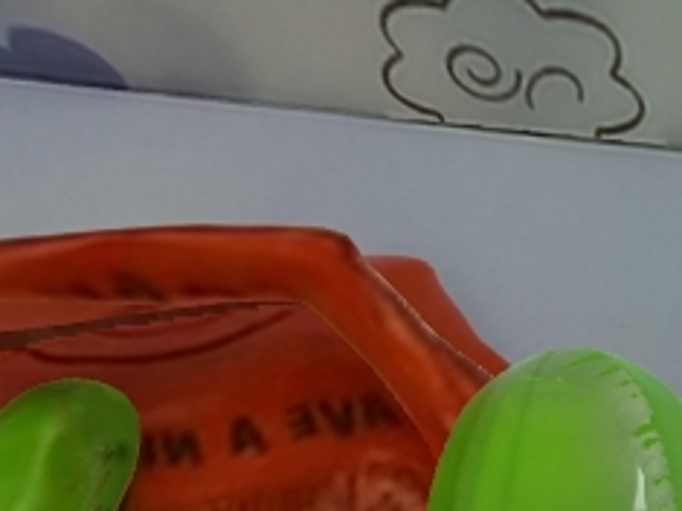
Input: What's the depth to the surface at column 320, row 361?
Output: It's 10.8 in away.
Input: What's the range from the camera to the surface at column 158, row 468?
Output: About 10.8 in from the camera.
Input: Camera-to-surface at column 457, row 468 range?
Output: The depth is 4.0 in.
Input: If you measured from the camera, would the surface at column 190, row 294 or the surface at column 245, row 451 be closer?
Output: The closer one is the surface at column 190, row 294.
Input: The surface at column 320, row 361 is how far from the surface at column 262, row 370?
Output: Around 0.9 in, point to point.
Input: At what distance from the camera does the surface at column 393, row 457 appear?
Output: I'd estimate 9.8 in.
